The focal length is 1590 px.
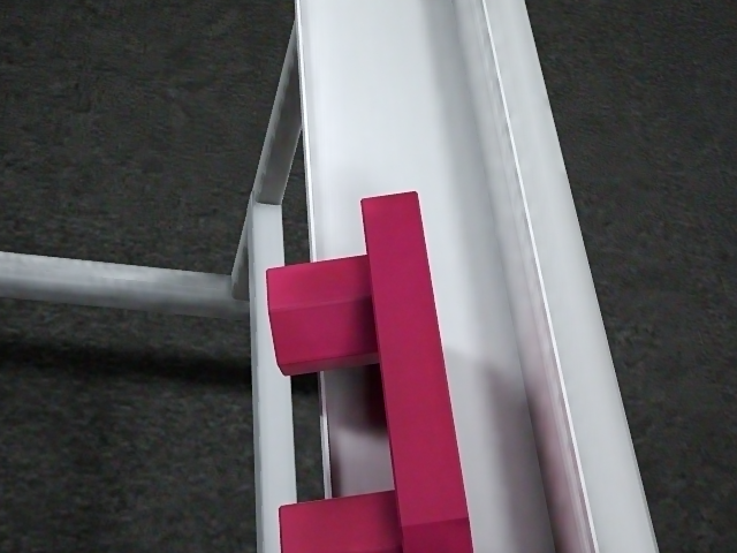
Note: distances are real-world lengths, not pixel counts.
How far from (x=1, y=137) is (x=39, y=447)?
39.1cm

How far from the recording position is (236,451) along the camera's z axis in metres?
1.359

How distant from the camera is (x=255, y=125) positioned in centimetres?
167.8

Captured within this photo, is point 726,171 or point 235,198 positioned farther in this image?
point 726,171

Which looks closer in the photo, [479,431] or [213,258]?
[479,431]

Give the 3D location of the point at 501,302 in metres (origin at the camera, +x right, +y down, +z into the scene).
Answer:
(0.048, 0.009, 0.578)

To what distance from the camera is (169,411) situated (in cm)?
137.2

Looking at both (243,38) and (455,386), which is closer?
(455,386)

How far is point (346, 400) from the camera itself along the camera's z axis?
1.724ft

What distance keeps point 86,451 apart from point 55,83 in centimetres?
48.5

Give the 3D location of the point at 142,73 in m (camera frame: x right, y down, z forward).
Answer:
(-0.242, -0.217, 1.696)

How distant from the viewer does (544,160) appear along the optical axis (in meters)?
0.608

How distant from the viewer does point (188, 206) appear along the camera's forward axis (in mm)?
1563

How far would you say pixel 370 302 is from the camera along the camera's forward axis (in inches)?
19.72

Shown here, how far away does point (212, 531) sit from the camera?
1293 mm

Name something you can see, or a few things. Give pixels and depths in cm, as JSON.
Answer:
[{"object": "pink holder", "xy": [348, 293], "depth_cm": 50.2}]

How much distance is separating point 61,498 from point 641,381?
579 mm

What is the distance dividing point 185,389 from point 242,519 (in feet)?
0.469
